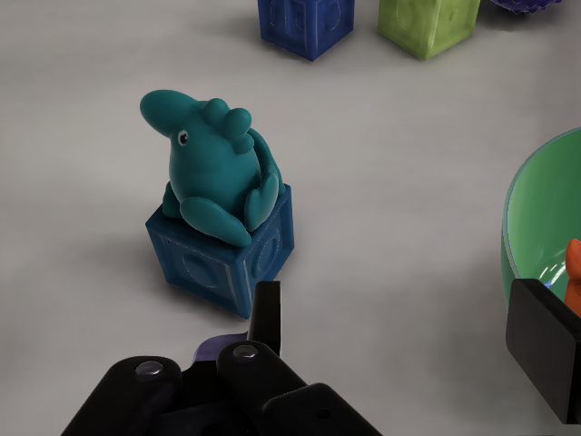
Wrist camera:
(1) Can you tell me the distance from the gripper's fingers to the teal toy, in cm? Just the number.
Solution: 11.1
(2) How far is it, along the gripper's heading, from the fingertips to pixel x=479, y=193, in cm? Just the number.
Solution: 18.9
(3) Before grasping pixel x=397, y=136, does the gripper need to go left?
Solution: nope
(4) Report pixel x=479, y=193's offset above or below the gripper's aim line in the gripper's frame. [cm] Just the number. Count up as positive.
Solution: -1.8
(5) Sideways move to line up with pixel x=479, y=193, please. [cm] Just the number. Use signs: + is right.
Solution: 8.9
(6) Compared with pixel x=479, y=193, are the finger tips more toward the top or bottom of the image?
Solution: bottom
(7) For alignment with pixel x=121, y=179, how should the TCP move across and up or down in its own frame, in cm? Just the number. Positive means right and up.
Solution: (-13.6, -1.4)
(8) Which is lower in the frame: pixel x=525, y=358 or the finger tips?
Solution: pixel x=525, y=358
